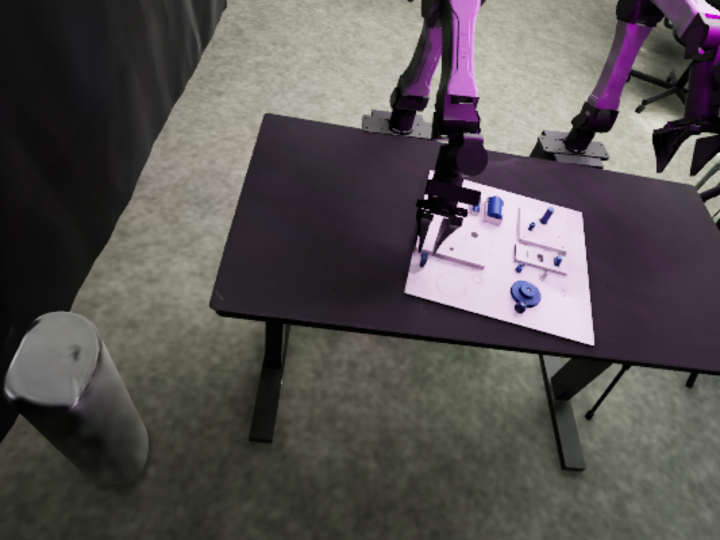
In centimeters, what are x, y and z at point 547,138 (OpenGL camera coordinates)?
(52.6, 36.9, -136.6)

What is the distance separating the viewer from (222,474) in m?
1.419

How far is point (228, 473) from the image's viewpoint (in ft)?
4.670

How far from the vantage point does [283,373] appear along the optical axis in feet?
5.266

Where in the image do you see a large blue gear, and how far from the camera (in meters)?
(532, 300), 0.978 meters

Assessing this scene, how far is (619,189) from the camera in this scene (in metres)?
1.278

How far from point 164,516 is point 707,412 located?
1878 mm

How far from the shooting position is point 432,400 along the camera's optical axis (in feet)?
5.442

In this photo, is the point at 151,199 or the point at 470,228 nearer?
the point at 470,228

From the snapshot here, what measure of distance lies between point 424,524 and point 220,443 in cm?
64.2

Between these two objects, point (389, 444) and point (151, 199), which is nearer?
point (389, 444)

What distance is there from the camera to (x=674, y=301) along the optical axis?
1.061 metres

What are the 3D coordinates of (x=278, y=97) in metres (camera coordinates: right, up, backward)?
(-0.420, 0.894, -2.563)

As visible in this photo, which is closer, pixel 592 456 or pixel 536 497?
pixel 536 497

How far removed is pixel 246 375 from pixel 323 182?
789 millimetres

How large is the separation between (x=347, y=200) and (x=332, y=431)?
80.1cm

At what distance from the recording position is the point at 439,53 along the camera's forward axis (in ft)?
3.400

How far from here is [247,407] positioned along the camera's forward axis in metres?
1.549

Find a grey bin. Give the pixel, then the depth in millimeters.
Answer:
(53, 363), 968 millimeters
